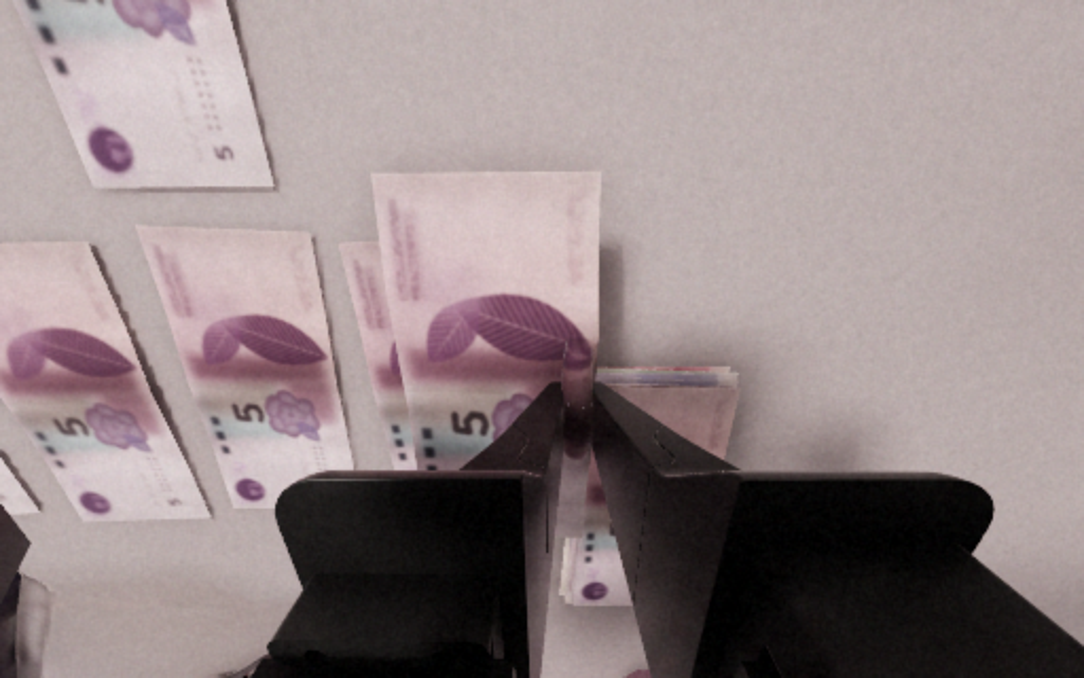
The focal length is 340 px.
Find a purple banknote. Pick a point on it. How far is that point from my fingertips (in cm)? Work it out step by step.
Where the fingertips would meet: pixel (572, 398), depth ≈ 11.2 cm
Purple banknote: pixel (227, 299), depth ≈ 13.6 cm
Forward = object depth - fingertip depth = 13.6 - 11.2 = 2.4 cm
Right of the fingertips ≈ -13.6 cm
Down from the fingertips ≈ -3.5 cm
Distance = √(forward² + right² + down²) = √(2.4² + (-13.6)² + (-3.5)²) = 14.2 cm
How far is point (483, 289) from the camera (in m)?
0.100
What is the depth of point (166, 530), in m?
0.177
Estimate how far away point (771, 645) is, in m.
0.037
